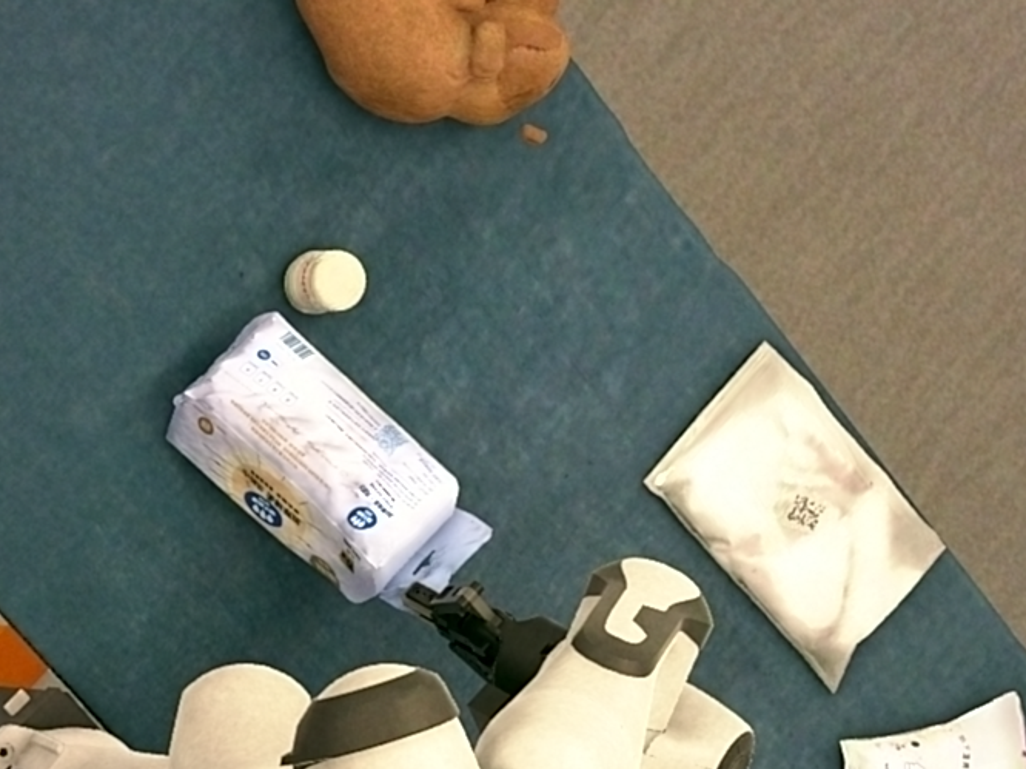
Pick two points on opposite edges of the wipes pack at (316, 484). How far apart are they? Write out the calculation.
Real size ≈ 13.8 cm
Edge pixels: (272, 533), (383, 413)
Size in pixels = √((383 - 272)² + (533 - 413)²) = 163 px
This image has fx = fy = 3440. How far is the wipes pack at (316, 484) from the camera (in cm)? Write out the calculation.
Depth = focal length × real size / size in pixels = 3440 × 13.8 / 163 = 291.2 cm
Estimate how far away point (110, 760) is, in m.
2.698
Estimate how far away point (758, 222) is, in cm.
408.1
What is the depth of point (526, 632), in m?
2.738
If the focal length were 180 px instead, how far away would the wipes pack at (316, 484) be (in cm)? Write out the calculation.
Depth = focal length × real size / size in pixels = 180 × 13.8 / 163 = 15.2 cm
